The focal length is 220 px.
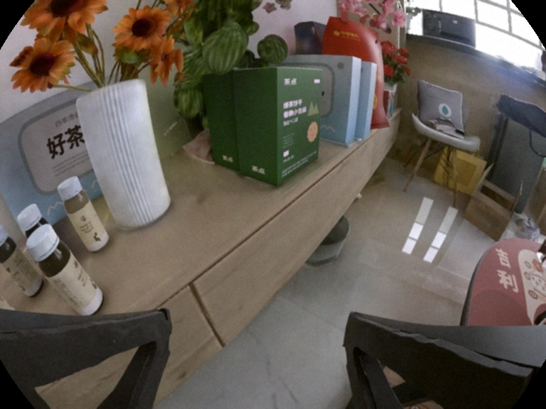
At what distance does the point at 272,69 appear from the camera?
0.252 meters

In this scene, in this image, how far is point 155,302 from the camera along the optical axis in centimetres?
19.4

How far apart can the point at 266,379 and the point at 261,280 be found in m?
0.333

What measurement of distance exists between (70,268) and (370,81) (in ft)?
2.249

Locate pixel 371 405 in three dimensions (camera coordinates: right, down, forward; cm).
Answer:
(2.8, 5.6, 3.7)

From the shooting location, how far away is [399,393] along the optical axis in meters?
0.188

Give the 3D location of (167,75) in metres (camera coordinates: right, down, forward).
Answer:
(-0.147, -0.180, 0.239)

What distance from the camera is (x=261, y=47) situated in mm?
386

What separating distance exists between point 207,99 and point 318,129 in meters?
0.225

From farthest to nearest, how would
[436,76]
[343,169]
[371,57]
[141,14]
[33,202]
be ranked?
[436,76] → [371,57] → [343,169] → [33,202] → [141,14]

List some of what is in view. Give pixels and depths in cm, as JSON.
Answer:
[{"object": "small bottle", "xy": [53, 257], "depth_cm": 11.2}, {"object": "white vase", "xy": [129, 166], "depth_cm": 23.0}, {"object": "green box", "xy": [286, 119], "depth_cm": 30.6}, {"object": "wooden furniture", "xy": [290, 244], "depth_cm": 41.7}]

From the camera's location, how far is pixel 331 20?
20.12 inches

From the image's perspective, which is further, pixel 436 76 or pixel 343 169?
pixel 436 76

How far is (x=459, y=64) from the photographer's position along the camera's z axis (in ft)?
2.919

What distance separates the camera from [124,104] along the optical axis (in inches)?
7.64

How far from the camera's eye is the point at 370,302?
0.615 metres

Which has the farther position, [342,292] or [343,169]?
[342,292]

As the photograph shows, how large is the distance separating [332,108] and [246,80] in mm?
301
